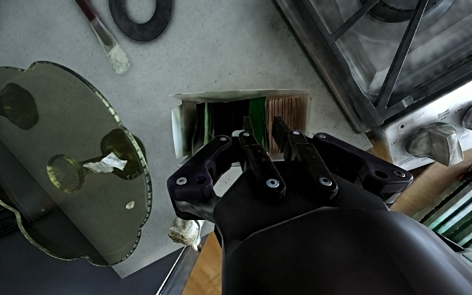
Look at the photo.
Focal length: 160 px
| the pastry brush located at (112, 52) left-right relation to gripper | left |
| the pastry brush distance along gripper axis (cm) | 19.0 |
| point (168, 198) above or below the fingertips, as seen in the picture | below |
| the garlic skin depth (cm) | 21.4 |
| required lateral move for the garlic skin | left |
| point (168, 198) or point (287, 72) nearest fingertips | point (287, 72) |
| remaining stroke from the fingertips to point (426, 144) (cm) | 1.8 |
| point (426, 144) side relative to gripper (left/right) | right |
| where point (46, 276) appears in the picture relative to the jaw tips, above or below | below |
